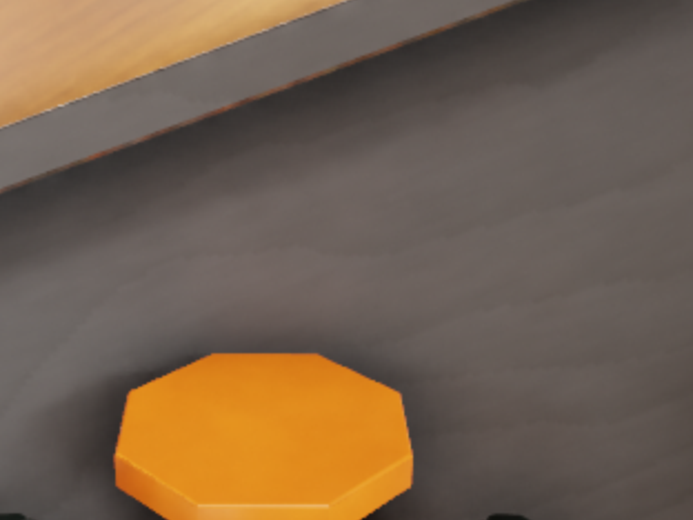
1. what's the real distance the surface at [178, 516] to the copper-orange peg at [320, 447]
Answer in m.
0.011 meters
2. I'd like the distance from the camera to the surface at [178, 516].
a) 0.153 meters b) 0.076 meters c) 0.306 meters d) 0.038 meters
b
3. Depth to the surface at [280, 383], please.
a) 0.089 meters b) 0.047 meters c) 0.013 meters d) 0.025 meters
a
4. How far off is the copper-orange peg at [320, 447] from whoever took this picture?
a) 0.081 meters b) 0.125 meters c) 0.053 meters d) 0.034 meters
a
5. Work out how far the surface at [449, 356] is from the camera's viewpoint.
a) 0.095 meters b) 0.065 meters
a
